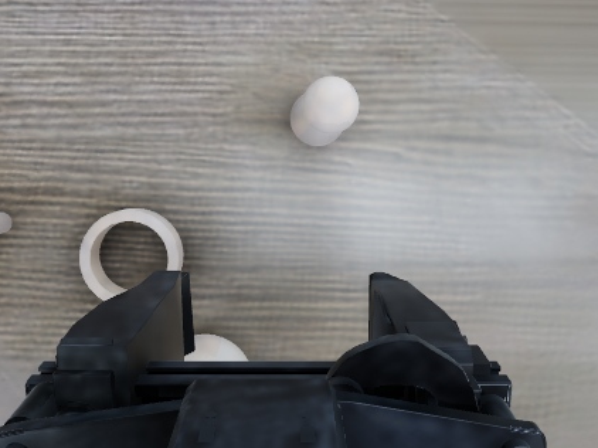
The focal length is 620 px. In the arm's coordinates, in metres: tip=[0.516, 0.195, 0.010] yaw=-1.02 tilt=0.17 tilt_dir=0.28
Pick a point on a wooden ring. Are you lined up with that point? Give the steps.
Wooden ring: pixel (88, 244)
Where the gripper would land: (271, 265)
Offset right in the image ≈ -0.075 m
Offset up in the image ≈ 0.012 m
Image right, in the arm's axes = (cos(yaw), sin(yaw)) = (cos(-1.02), sin(-1.02)) = (0.523, -0.852)
Image up, in the arm's axes = (-sin(yaw), cos(yaw)) = (0.852, 0.523)
Move = offset right × image right + offset up × image up = -0.075 × (0.523, -0.852) + 0.012 × (0.852, 0.523) = (-0.029, 0.070) m
Goal = tip + move = (0.516, 0.195) + (-0.029, 0.070) = (0.487, 0.265) m
Length of the move = √((-0.029)² + 0.070²) = 0.076 m
Lined up (within 0.02 m)? 0.076 ≥ 0.02, so no
